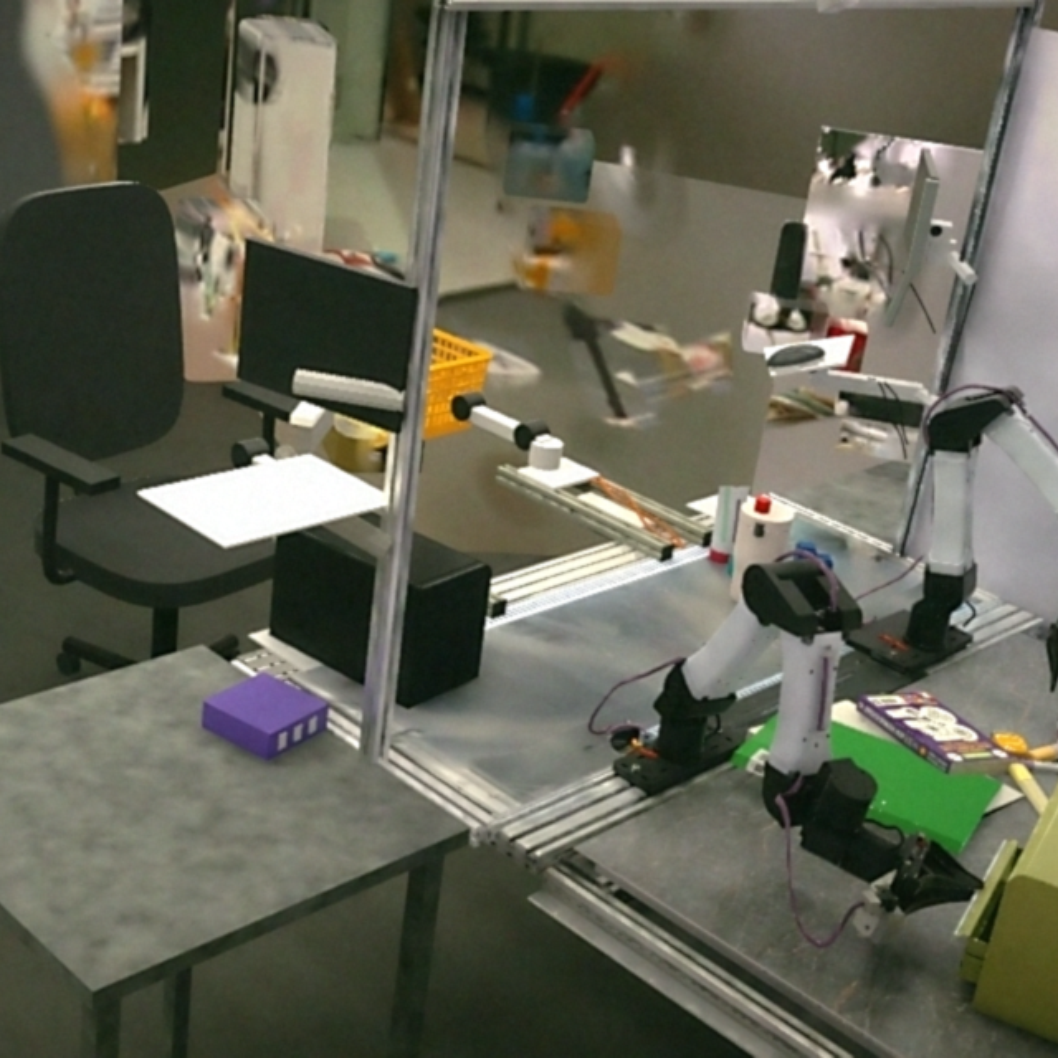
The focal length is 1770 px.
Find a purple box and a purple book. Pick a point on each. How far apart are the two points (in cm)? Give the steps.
Purple box: pixel (242, 718), depth: about 230.6 cm
Purple book: pixel (953, 738), depth: about 249.8 cm
Gap across the image: about 98.3 cm
Depth gap = 249.8 - 230.6 = 19.2 cm
Total distance = sqrt(gap across the image^2 + depth gap^2) = sqrt(98.3^2 + 19.2^2) = 100.2 cm
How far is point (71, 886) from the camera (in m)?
2.003
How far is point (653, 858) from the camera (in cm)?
218.6
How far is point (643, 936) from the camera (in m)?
2.080
